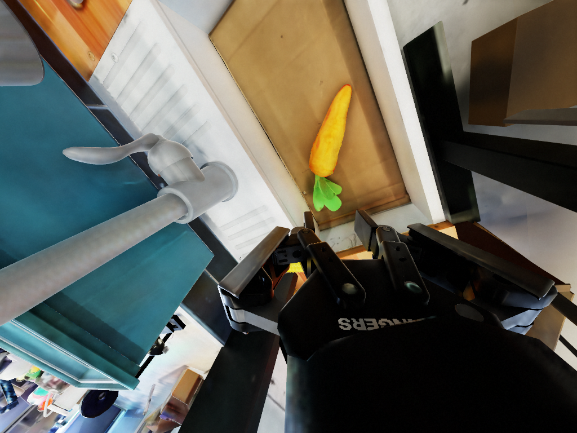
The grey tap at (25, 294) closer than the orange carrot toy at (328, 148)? yep
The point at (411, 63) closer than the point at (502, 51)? nope
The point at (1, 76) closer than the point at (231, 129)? yep
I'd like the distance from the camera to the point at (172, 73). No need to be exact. approximately 17 cm
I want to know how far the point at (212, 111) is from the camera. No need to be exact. approximately 18 cm
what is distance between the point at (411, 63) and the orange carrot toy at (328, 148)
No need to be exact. approximately 55 cm
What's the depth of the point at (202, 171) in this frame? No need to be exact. approximately 18 cm
